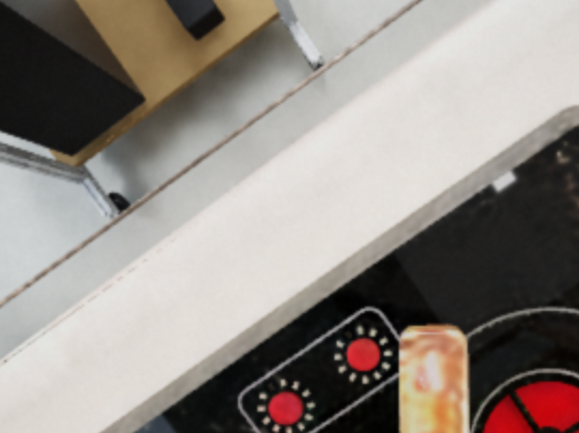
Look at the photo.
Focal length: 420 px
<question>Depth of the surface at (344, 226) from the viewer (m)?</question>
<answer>It's roughly 0.163 meters from the lens.</answer>
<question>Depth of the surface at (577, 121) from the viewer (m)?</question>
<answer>It's roughly 0.139 meters from the lens.</answer>
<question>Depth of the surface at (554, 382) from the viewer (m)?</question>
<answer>It's roughly 0.126 meters from the lens.</answer>
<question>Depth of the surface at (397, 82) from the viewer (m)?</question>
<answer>It's roughly 0.165 meters from the lens.</answer>
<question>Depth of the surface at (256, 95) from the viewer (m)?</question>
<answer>It's roughly 0.890 meters from the lens.</answer>
